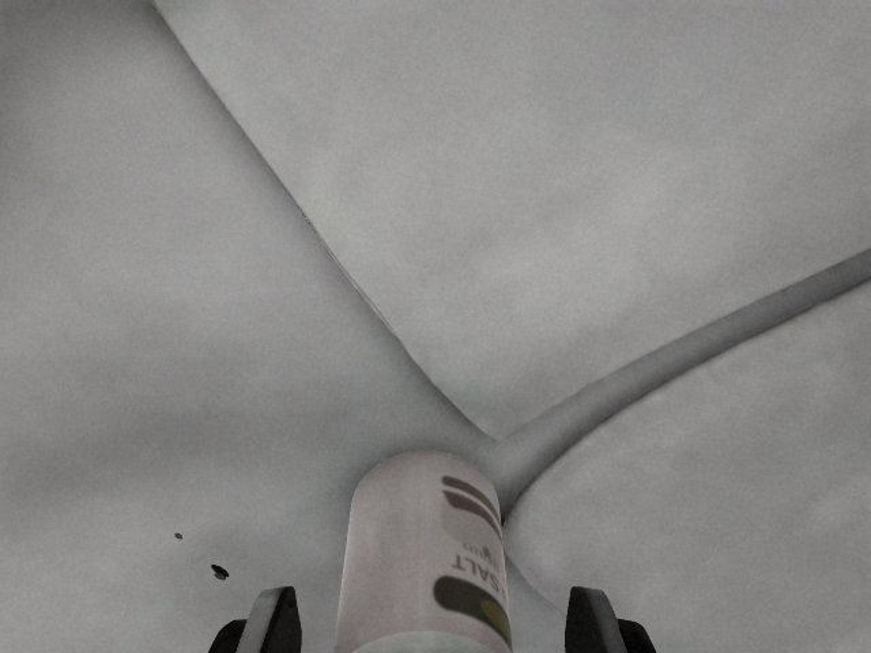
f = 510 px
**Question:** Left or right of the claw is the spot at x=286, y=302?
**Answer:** Left, no doubt.

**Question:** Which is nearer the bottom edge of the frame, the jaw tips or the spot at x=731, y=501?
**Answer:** The jaw tips are closer to the bottom edge than the spot at x=731, y=501.

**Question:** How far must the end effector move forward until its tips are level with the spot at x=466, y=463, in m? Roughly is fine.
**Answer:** Roughly 0.03 metres ahead of the tips.

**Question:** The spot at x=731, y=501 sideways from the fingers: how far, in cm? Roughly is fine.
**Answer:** 8 centimetres to the right, more or less.

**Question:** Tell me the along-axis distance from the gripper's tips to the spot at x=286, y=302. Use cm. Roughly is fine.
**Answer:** About 3 centimetres.

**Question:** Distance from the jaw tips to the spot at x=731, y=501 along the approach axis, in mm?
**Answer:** Something like 26 millimetres.

